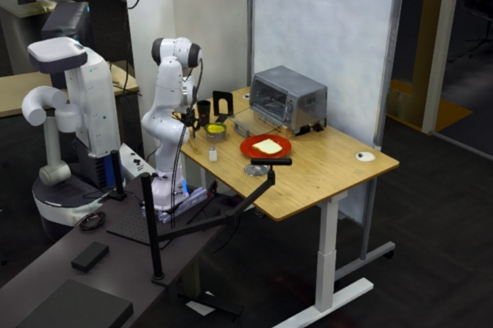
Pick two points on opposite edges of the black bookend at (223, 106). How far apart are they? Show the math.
Actual size ≈ 16.3 cm
Edge pixels: (222, 91), (224, 121)
Apparent size = √((224 - 222)² + (121 - 91)²) = 30 px
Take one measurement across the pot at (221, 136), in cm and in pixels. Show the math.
Actual size ≈ 11.0 cm
Edge pixels: (205, 131), (226, 131)
Apparent size = 226 - 205 = 21 px
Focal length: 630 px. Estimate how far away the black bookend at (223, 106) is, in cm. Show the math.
Distance = focal length · actual size / apparent size = 630 · 16.3 / 30 = 342.3 cm
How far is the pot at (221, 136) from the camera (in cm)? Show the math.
Distance = focal length · actual size / apparent size = 630 · 11.0 / 21 = 330.0 cm
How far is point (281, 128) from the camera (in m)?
3.260
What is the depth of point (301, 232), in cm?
398.0
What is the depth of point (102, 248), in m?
2.658
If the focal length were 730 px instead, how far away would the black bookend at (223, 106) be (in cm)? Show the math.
Distance = focal length · actual size / apparent size = 730 · 16.3 / 30 = 396.6 cm
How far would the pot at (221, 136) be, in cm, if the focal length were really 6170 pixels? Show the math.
Distance = focal length · actual size / apparent size = 6170 · 11.0 / 21 = 3231.9 cm
